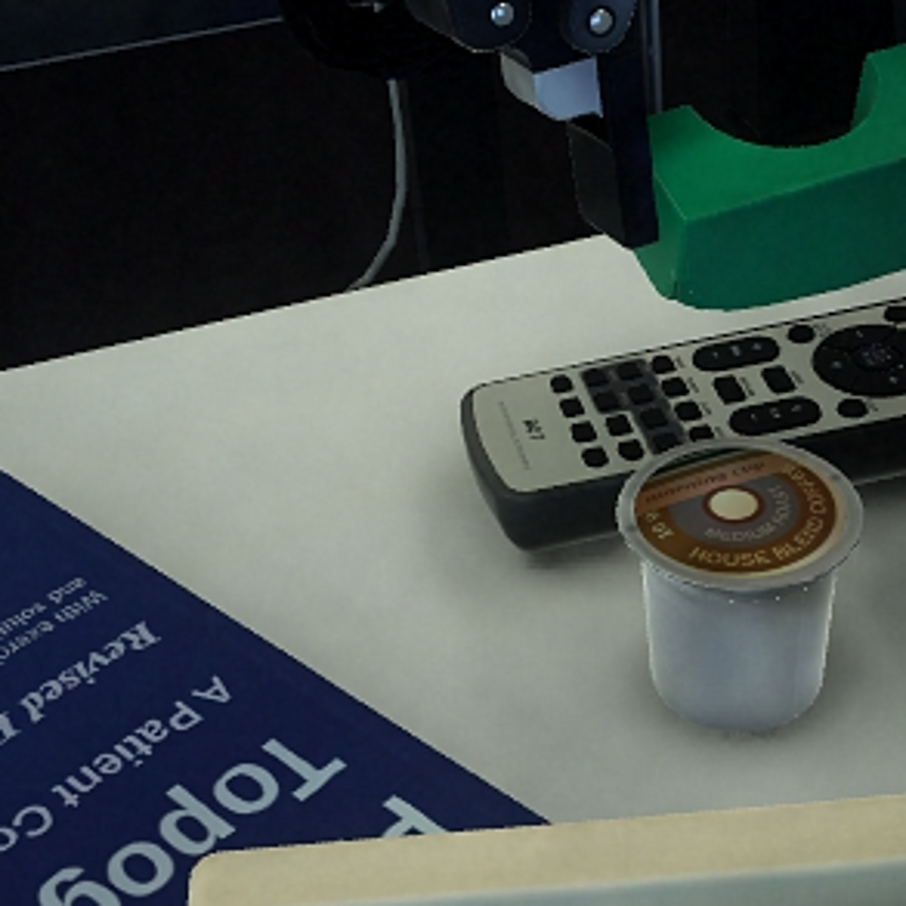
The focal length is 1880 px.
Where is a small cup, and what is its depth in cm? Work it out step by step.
Location: (771, 555)
Edges: (686, 718), (760, 439)
Size in pixels = √((760 − 686)² + (718 − 439)²) = 289 px
Real size ≈ 6.0 cm
Depth = focal length × real size ÷ size in pixels = 1880 × 6.0 ÷ 289 = 39.0 cm
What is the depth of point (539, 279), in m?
0.55
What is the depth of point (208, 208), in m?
2.19
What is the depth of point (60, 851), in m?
0.32
